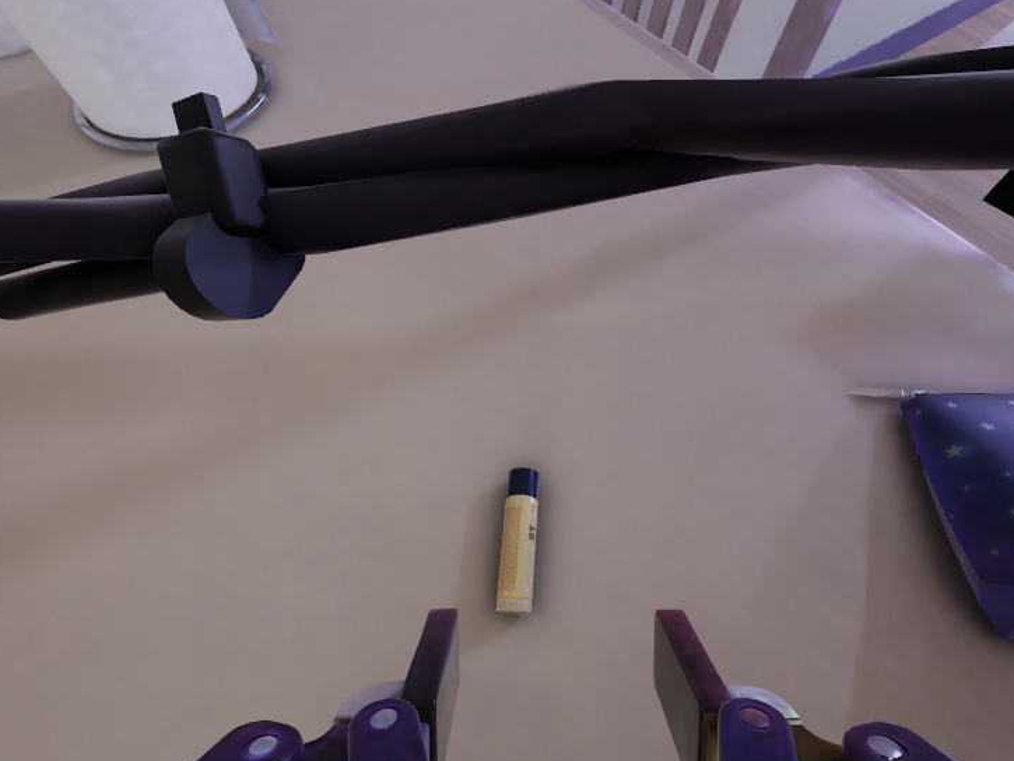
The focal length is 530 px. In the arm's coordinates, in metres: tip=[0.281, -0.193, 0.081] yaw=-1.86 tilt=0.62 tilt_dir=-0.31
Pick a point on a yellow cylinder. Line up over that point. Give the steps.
Yellow cylinder: pixel (512, 543)
Going straight down, the gripper lands at: (540, 662)
Gap right in the picture ≈ -0.013 m
Gap up in the picture ≈ 0.049 m
Picture right, in the arm's axes = (cos(yaw), sin(yaw)) = (cos(-1.86), sin(-1.86)) = (-0.285, -0.958)
Picture up, in the arm's axes = (-sin(yaw), cos(yaw)) = (0.958, -0.285)
Move = gap right × picture right + gap up × picture up = -0.013 × (-0.285, -0.958) + 0.049 × (0.958, -0.285) = (0.051, -0.002) m
New position = tip + move = (0.281, -0.193) + (0.051, -0.002) = (0.332, -0.195) m
Distance to move = √(0.051² + (-0.002)²) = 0.051 m
Already lined up (within 0.02 m)? 0.051 ≥ 0.02, so no
